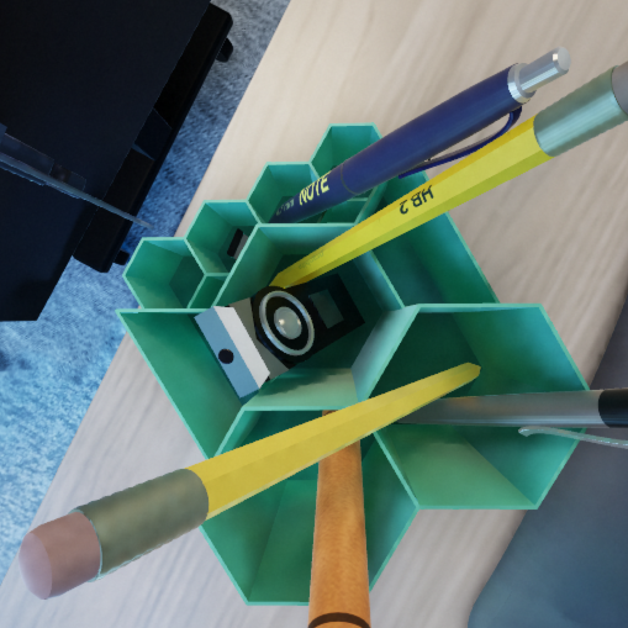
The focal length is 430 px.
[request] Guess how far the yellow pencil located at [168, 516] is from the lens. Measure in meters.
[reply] Looks like 0.049 m.
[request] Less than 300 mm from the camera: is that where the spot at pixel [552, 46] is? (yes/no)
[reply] yes
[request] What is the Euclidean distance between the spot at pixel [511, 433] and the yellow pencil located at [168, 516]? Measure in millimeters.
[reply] ~118 mm
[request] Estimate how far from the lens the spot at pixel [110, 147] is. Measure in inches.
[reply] Around 17.0 in.
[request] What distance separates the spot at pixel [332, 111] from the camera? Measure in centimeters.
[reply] 19.4 cm.
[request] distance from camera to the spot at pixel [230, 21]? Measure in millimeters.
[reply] 856 mm or so.
